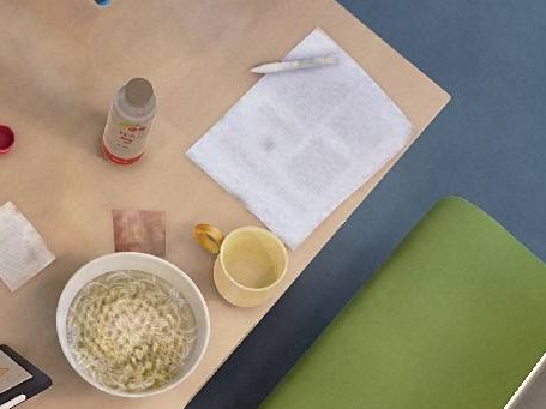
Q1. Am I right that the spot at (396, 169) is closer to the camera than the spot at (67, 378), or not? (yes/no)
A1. no

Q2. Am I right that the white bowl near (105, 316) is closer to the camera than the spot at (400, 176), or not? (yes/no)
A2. yes

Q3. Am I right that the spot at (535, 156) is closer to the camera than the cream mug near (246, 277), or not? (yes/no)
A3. no

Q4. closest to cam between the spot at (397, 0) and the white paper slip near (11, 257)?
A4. the white paper slip near (11, 257)

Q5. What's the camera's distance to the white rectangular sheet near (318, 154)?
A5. 2.6 m

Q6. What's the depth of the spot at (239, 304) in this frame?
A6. 2.5 m

